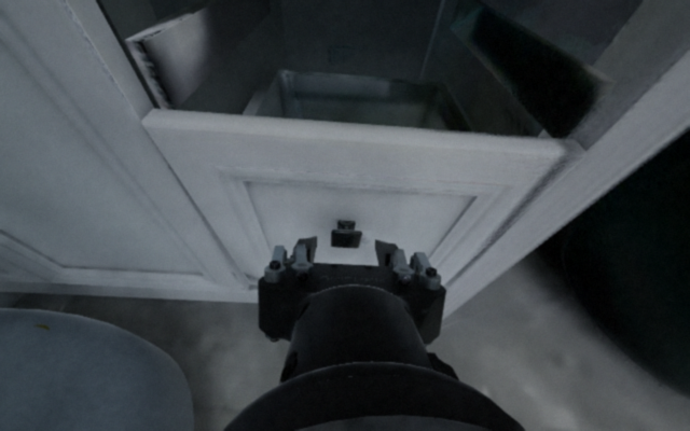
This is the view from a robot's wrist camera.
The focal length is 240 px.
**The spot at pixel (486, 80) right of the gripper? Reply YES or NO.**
YES.

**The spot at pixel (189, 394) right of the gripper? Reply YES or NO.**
NO.

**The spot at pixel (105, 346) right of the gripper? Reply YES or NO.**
NO.

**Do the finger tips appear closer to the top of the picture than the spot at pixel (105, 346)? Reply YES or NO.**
YES.

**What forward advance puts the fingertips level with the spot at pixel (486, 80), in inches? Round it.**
~3 inches.

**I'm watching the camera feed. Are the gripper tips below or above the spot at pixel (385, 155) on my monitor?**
Below.

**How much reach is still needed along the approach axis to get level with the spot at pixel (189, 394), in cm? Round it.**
~12 centimeters.

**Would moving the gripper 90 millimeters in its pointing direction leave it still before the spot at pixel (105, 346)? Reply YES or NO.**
NO.

